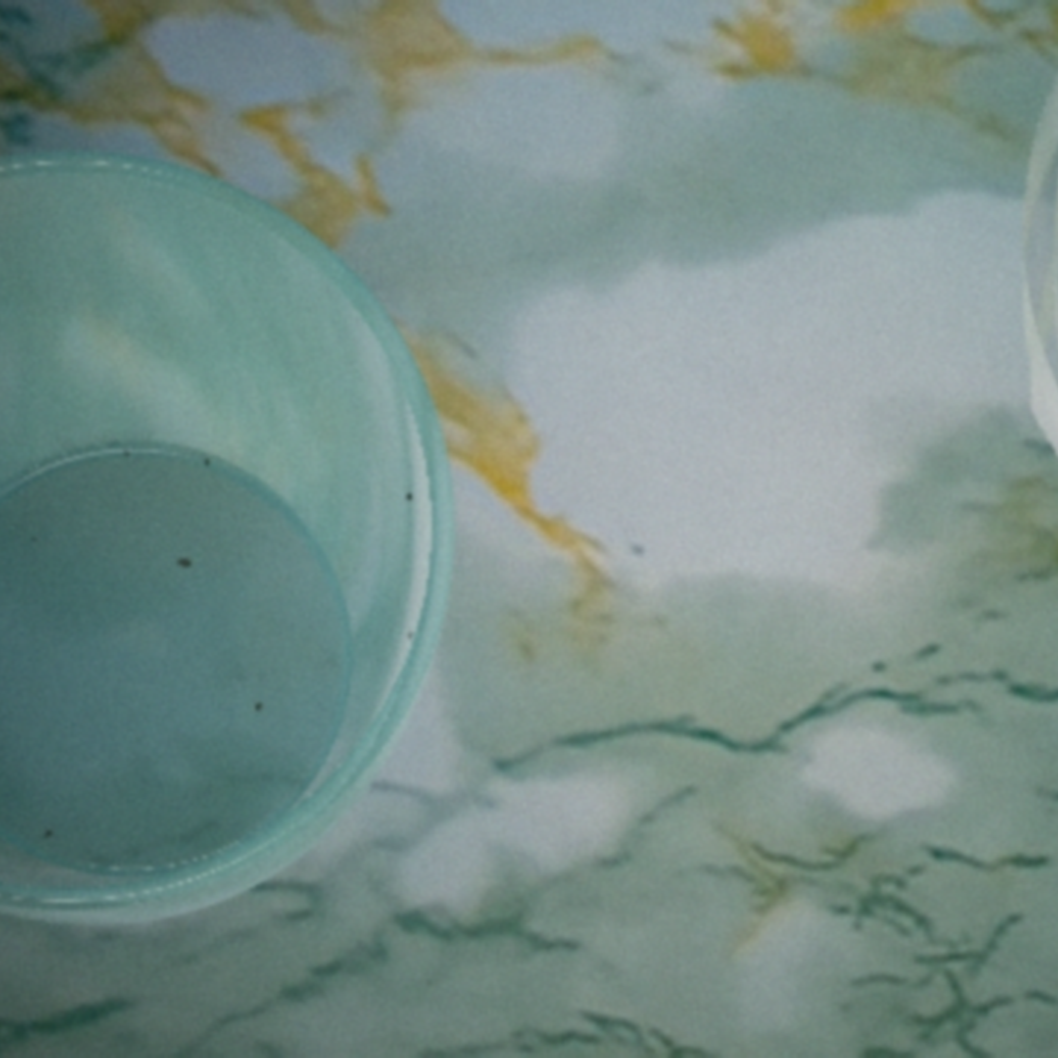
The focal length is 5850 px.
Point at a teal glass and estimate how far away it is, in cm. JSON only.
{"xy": [86, 677], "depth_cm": 71.2}
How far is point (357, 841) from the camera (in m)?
0.716
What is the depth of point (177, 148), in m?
0.728
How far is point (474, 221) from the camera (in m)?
0.728
